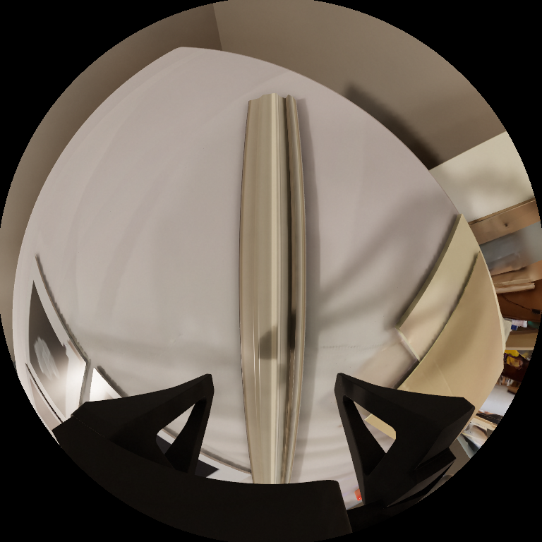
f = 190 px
Along the viewing direction, how far away is the surface at [249, 356] in mm? Answer: 118
Less than 300mm between the lens and the surface at [88, 159]? Reply YES or NO. Answer: YES
What's the straight distance from the surface at [88, 159] over to the surface at [348, 97] in mm? Answer: 1054
Which is the more distant of the surface at [207, 153] and the surface at [348, 97]? Answer: surface at [348, 97]
does the surface at [258, 301] sit further than 190mm away from the lens
Reply YES or NO. Answer: NO
the depth at the surface at [139, 153] in mm? Answer: 125
Where along the depth axis is the surface at [99, 265], counting from the camera in mm? Answer: 123
need distance the surface at [258, 301] to the surface at [99, 265]
[mm] Answer: 151
